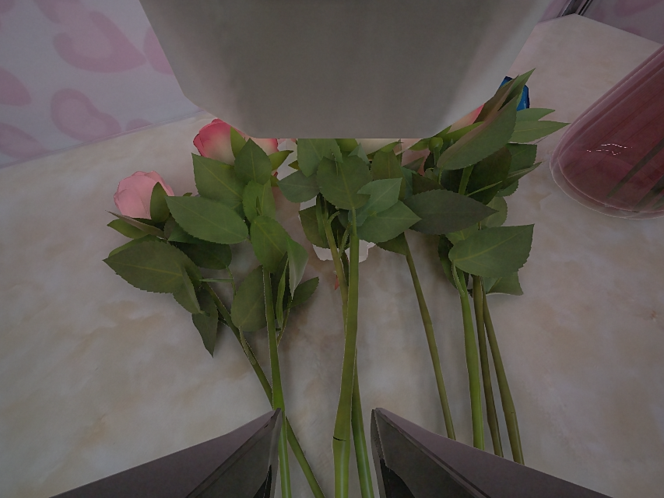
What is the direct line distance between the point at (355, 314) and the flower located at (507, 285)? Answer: ~118 mm
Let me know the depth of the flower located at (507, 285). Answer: ~169 mm
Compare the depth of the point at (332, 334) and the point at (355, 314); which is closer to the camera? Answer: the point at (355, 314)
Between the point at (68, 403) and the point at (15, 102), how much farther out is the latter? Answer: ~97 mm
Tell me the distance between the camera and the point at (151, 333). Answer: ~157 mm
